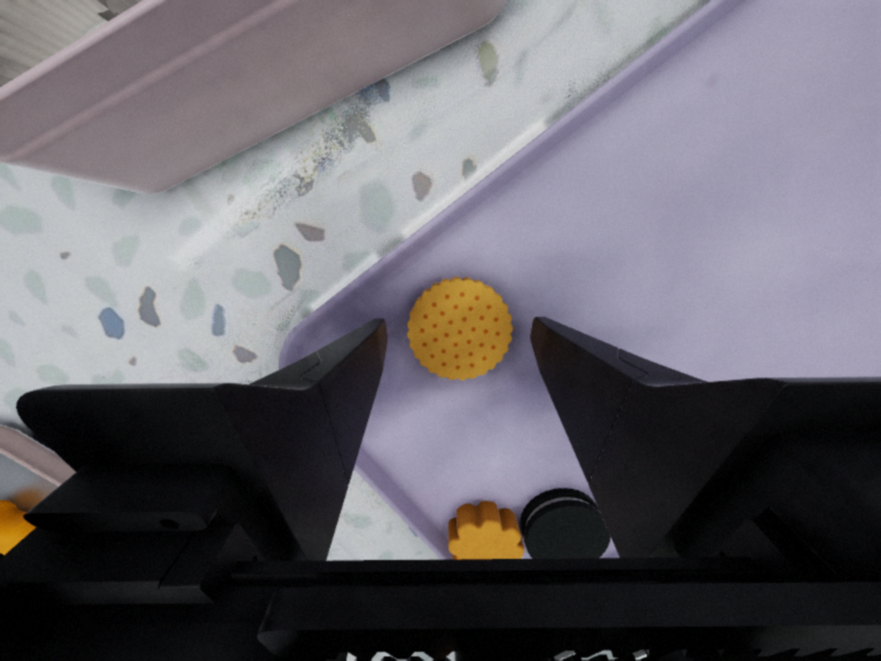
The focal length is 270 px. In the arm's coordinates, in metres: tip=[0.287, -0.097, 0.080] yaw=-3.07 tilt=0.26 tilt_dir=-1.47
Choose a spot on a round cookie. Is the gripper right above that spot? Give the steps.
Round cookie: pixel (472, 318)
Where the gripper would land: (457, 325)
Offset right in the image ~ 0.006 m
Offset up in the image ~ 0.004 m
Image right, in the arm's axes = (cos(yaw), sin(yaw)) = (cos(-3.07), sin(-3.07)) = (-0.997, -0.072)
Image up, in the arm's axes = (-sin(yaw), cos(yaw)) = (0.072, -0.997)
Move = offset right * image right + offset up * image up = 0.006 * (-0.997, -0.072) + 0.004 * (0.072, -0.997) = (-0.006, -0.004) m
Target = tip + move = (0.287, -0.097) + (-0.006, -0.004) = (0.281, -0.101) m
Distance to move = sqrt((-0.006)**2 + (-0.004)**2) = 0.007 m
Lined up (within 0.02 m)? 0.007 < 0.02, so yes
